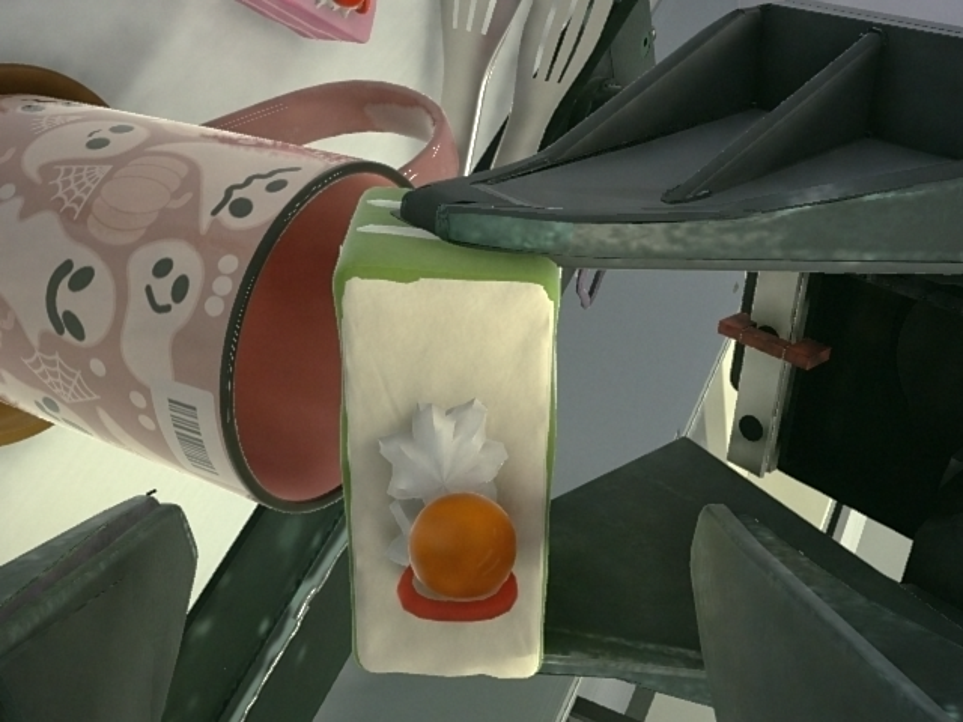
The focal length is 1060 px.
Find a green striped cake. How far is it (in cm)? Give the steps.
Position in the image: (458, 384)
Edges: (340, 429), (556, 435)
Span in pixels = √((556 - 340)² + (435 - 429)²) = 216 px
True span ≈ 2.8 cm
Distance = focal length × true span / span in pixels = 1060 × 2.8 / 216 = 13.7 cm
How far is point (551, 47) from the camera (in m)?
0.564
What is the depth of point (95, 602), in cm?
11.5
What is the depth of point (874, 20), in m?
0.162
